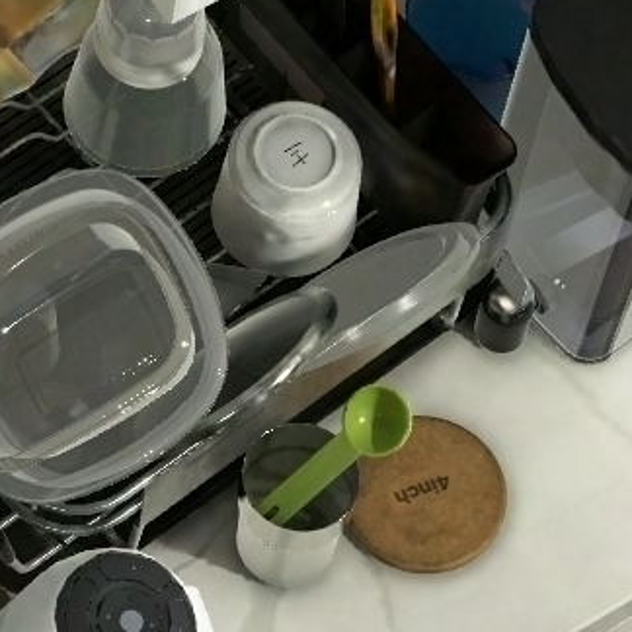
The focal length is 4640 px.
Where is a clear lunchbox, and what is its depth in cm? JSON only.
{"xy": [26, 369], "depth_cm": 262.2}
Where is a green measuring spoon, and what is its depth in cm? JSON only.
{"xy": [385, 434], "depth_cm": 266.1}
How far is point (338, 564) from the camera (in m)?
2.730
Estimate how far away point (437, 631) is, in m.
2.718
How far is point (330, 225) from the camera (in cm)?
268.9
